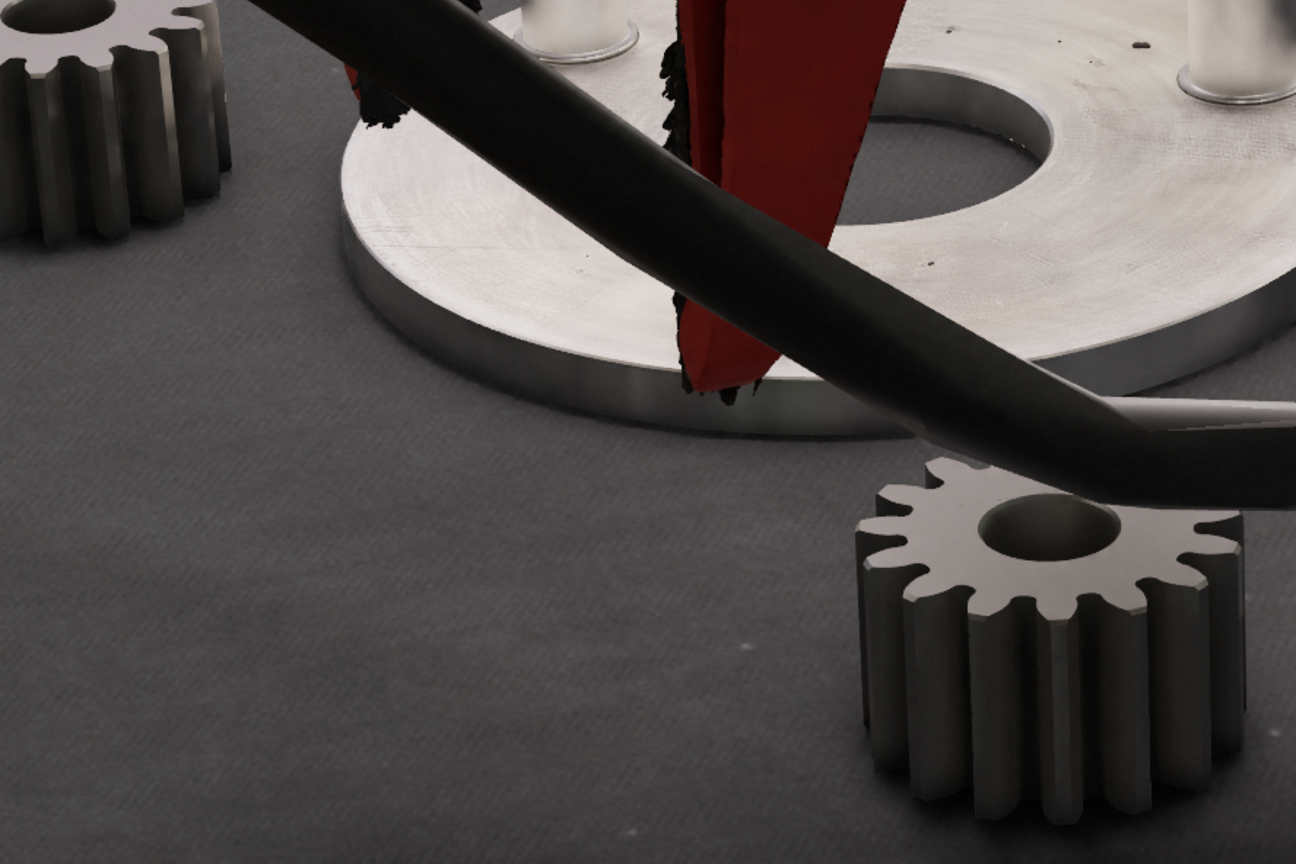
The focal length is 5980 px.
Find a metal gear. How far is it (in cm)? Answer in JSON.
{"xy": [1055, 631], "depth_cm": 63.4}
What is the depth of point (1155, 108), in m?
0.792
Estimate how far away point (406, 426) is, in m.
0.740
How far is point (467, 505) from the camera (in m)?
0.720
